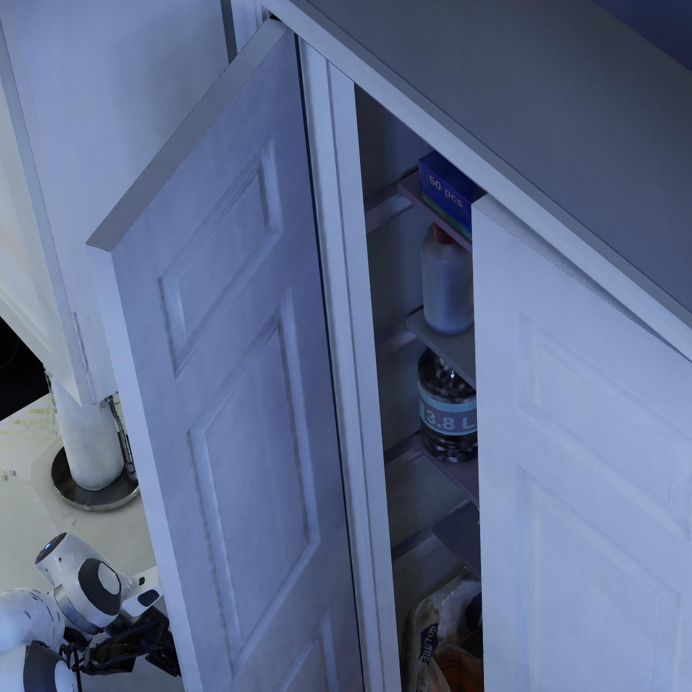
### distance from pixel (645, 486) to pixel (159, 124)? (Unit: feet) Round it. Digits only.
3

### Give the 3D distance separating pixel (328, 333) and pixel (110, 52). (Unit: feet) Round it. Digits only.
2

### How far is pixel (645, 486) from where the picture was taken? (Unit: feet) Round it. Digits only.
8

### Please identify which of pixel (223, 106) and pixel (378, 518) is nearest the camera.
pixel (223, 106)

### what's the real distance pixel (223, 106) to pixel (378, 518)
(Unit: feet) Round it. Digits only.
4

